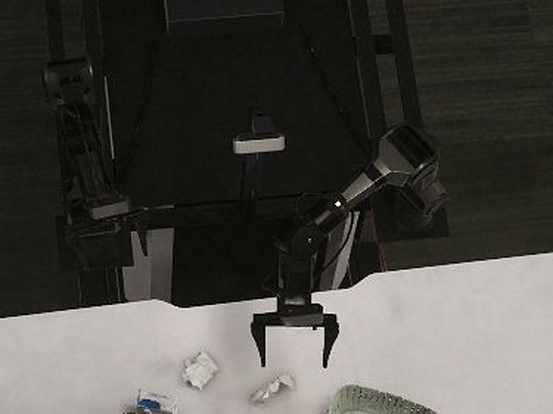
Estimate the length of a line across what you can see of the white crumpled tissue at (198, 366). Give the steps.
Real size ~ 5.8 cm
Endpoints: (189, 380), (207, 356)
Size in the image = sqrt((207 - 189)**2 + (380 - 356)**2) = 30 px
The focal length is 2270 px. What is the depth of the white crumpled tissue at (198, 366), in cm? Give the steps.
Depth = focal length * real size / size in the image = 2270 * 5.8 / 30 = 438.9 cm
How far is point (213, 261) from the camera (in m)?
4.647
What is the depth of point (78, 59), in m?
4.240
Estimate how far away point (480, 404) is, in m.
4.238
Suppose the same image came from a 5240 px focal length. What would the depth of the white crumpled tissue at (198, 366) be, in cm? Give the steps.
Depth = focal length * real size / size in the image = 5240 * 5.8 / 30 = 1013.1 cm
